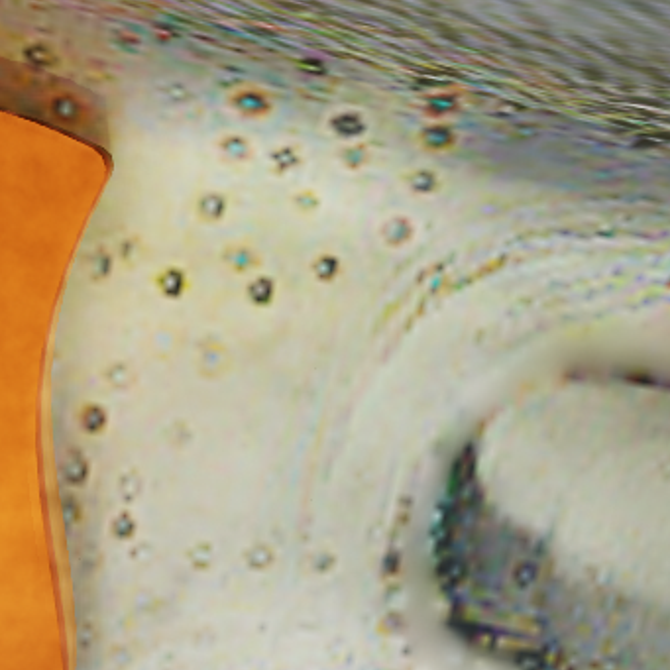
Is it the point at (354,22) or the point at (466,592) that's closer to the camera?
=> The point at (354,22).
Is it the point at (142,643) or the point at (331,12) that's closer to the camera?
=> The point at (331,12).
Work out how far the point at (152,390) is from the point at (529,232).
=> 5.5 cm.
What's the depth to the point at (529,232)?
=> 15.3 cm.
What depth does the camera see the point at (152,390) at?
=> 15.3 cm.
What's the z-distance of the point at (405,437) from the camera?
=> 16.0 cm.
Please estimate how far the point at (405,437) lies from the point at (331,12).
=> 7.5 cm.
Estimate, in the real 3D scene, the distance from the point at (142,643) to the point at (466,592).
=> 4.7 cm.
